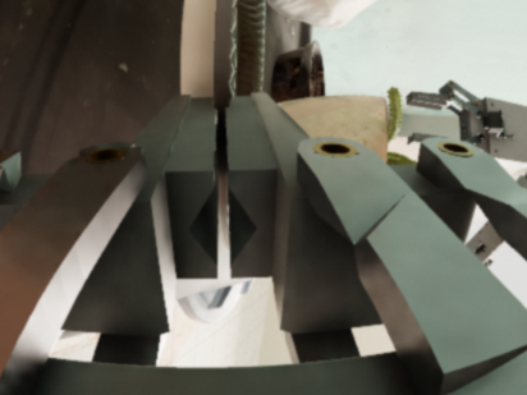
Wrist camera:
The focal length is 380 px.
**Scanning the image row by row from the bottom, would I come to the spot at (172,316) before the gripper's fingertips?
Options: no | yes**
yes

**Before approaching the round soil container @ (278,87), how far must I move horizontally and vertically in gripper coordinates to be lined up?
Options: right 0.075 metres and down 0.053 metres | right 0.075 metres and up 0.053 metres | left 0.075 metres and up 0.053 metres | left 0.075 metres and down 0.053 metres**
right 0.075 metres and down 0.053 metres

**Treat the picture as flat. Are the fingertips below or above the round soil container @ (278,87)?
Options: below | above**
below

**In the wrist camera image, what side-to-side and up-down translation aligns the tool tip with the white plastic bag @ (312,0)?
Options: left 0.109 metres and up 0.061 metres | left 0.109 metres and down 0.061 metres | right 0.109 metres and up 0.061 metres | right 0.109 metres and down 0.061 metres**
right 0.109 metres and up 0.061 metres

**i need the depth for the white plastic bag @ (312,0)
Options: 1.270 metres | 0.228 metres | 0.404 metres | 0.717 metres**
0.404 metres

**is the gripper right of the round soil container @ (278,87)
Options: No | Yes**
No

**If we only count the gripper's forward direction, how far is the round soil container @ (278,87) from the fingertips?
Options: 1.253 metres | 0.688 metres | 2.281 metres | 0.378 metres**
0.378 metres

